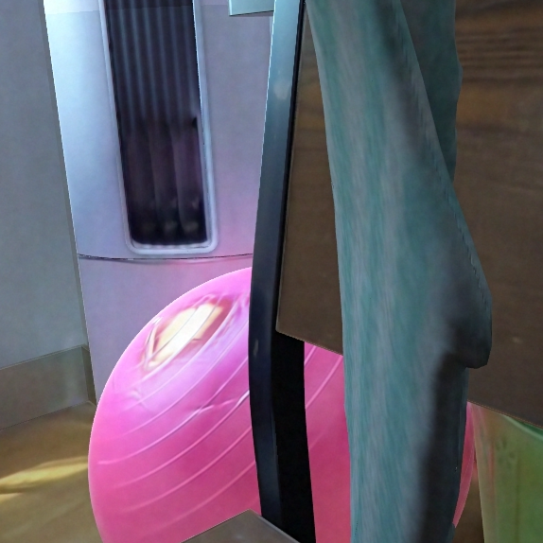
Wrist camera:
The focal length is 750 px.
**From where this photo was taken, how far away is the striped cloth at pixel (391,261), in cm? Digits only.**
8.3

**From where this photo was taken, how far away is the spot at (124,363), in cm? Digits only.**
88.8

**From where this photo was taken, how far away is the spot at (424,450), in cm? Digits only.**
7.7

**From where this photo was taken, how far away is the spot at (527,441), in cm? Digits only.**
85.4

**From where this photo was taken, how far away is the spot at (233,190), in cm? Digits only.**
113.5

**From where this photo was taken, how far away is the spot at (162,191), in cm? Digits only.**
113.4

